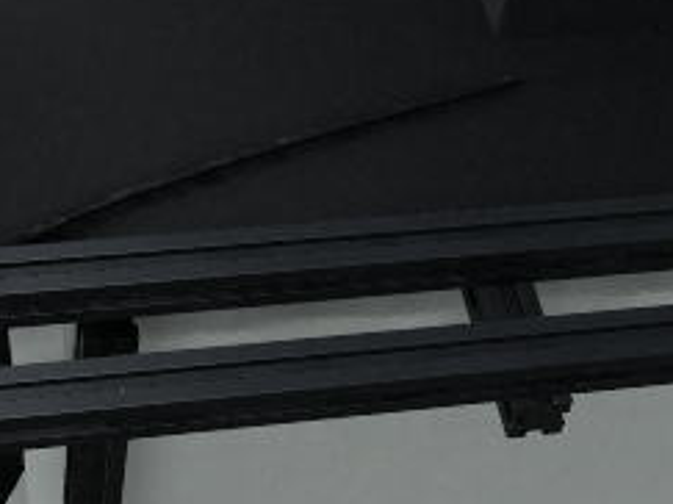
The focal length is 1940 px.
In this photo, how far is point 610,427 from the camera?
53.03 inches

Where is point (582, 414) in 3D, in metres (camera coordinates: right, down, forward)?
(0.167, 0.109, 1.324)

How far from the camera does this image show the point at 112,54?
1098mm

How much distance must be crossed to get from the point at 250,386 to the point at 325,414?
0.047 meters

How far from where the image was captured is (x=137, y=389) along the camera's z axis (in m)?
0.932

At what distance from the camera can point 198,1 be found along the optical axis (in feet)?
3.720

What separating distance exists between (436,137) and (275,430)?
262 mm

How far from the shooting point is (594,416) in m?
1.330

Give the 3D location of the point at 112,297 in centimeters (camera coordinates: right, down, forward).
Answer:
(-11.4, 2.3, 98.5)

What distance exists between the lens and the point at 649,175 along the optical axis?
109.8 cm

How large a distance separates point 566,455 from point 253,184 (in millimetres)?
414

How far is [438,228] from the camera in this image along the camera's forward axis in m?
1.021

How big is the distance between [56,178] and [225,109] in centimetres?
10.8

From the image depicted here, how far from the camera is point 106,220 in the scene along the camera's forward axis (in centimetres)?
102.4

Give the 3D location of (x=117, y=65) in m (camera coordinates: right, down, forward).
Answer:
(-0.124, -0.106, 1.093)

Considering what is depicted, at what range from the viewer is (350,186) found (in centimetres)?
106.1
